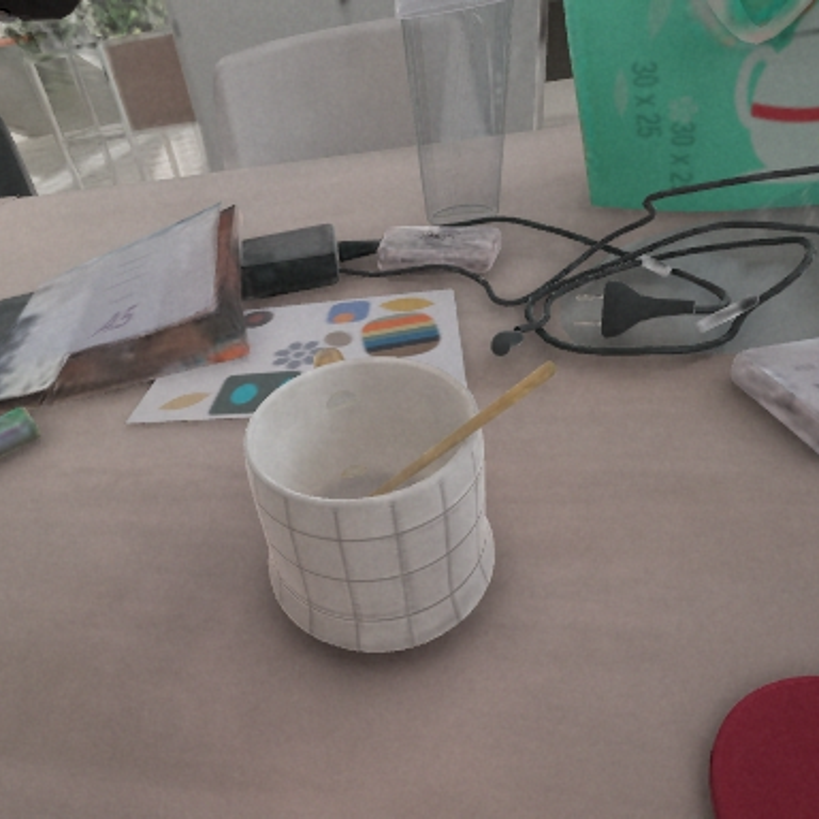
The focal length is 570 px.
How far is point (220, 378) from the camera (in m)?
0.376
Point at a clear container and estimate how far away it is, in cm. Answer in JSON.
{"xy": [455, 146], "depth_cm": 47.0}
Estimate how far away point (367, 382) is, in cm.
22.9
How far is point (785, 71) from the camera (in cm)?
40.5
